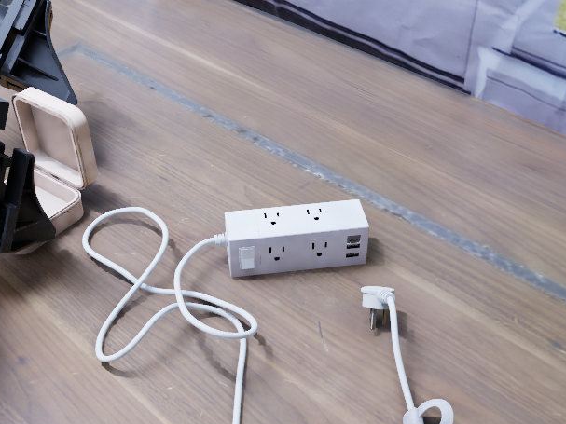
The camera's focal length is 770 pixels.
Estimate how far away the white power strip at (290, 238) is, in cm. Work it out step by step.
Real size ≈ 15.6 cm
Opposite edges: (215, 246), (369, 230)
Size in the image = √((369 − 215)² + (246 − 230)²) = 155 px
Depth = focal length × real size / size in the image = 770 × 15.6 / 155 = 77.5 cm
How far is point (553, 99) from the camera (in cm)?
95.8
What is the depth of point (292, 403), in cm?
66.2
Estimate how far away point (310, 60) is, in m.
1.138
